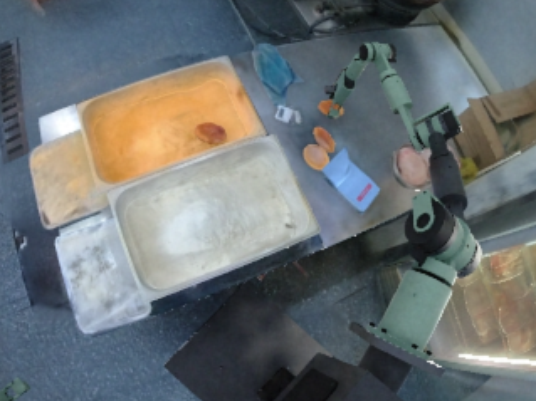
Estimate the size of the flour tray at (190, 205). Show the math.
Real size ~ 53.0 cm
Opposite edges: (124, 248), (298, 183)
Apparent size = sqrt((298 - 124)**2 + (248 - 183)**2) = 186 px
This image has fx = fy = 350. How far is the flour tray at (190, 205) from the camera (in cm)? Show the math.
Depth = focal length * real size / apparent size = 350 * 53.0 / 186 = 99.7 cm
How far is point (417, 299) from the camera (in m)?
0.51
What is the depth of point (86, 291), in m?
0.97
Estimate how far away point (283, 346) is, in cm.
142.5
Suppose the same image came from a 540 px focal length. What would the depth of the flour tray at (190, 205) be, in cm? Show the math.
Depth = focal length * real size / apparent size = 540 * 53.0 / 186 = 153.9 cm
